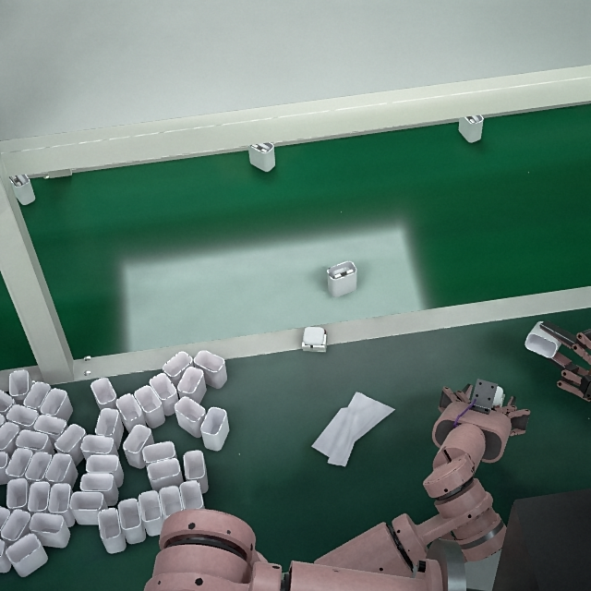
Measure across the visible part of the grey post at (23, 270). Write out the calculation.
Actual size ≈ 5.4 cm
Edges: (3, 278), (40, 265)
Apparent size = sqrt((40 - 3)^2 + (278 - 265)^2) = 39 px
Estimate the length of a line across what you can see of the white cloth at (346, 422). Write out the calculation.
Actual size ≈ 4.9 cm
Edges: (337, 414), (361, 436)
Apparent size = sqrt((361 - 337)^2 + (436 - 414)^2) = 33 px
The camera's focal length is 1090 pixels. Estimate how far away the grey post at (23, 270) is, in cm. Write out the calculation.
Distance = focal length * actual size / apparent size = 1090 * 5.4 / 39 = 150.9 cm
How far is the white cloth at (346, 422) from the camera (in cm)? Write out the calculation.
Distance = focal length * actual size / apparent size = 1090 * 4.9 / 33 = 161.8 cm
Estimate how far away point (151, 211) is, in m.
1.853
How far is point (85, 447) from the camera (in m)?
1.529
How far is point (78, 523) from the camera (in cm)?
148.9
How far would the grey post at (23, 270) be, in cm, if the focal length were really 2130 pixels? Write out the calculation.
Distance = focal length * actual size / apparent size = 2130 * 5.4 / 39 = 294.9 cm
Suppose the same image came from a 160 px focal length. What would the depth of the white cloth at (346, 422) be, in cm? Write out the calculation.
Distance = focal length * actual size / apparent size = 160 * 4.9 / 33 = 23.8 cm
